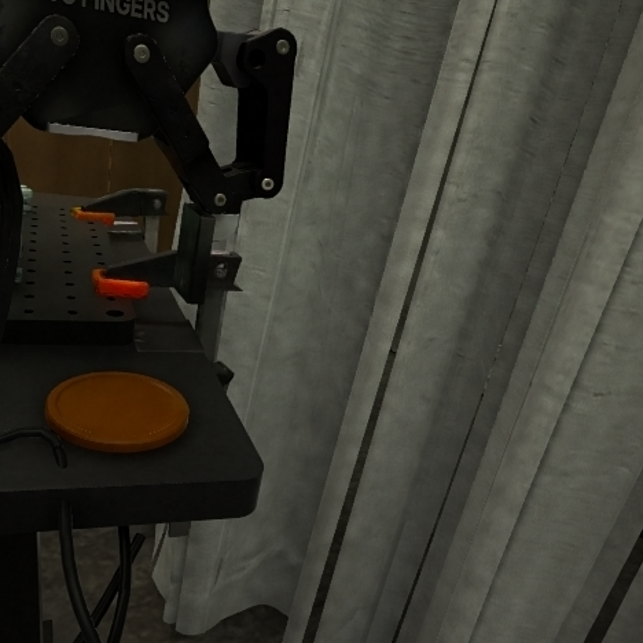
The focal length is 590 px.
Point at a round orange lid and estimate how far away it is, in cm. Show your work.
Location: (139, 415)
Edges: (45, 412), (189, 412)
Size in pixels = 189 - 45 = 144 px
Real size ≈ 6.7 cm
Depth = focal length · real size / size in pixels = 590 · 6.7 / 144 = 27.5 cm
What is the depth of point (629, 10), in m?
0.64
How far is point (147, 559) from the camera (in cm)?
132.3
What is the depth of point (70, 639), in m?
1.12
